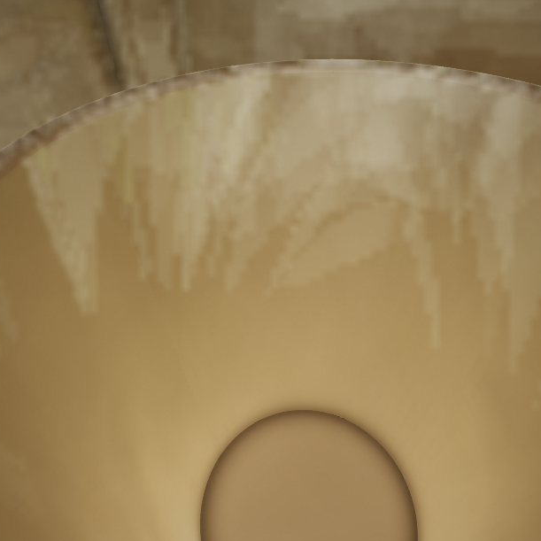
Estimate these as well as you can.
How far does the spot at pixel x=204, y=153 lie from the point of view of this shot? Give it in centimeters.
~7.9 cm

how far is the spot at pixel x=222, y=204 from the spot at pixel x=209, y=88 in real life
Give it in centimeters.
~2.3 cm

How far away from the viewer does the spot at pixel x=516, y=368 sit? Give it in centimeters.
~7.7 cm

